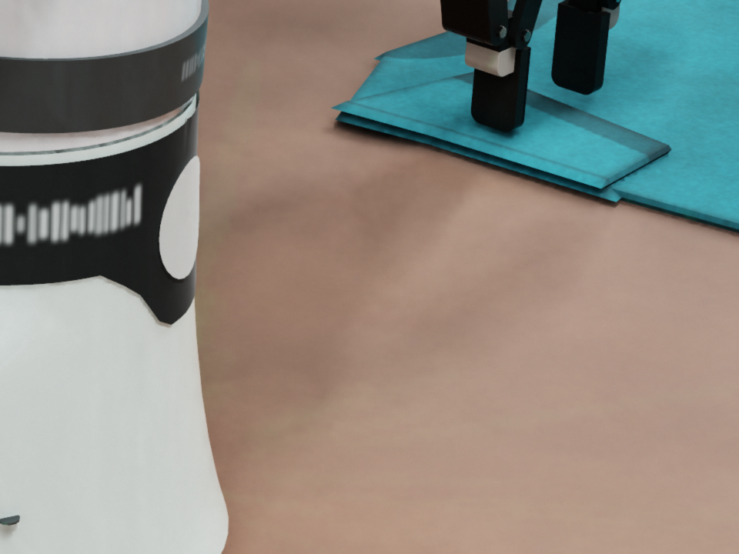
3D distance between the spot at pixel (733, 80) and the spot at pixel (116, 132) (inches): 22.1
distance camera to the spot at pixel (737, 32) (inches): 50.8
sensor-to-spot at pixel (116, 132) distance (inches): 28.6
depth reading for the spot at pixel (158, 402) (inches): 30.4
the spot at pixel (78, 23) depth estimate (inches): 27.7
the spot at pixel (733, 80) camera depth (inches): 48.6
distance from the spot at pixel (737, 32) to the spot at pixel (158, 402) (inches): 23.1
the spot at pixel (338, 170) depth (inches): 44.2
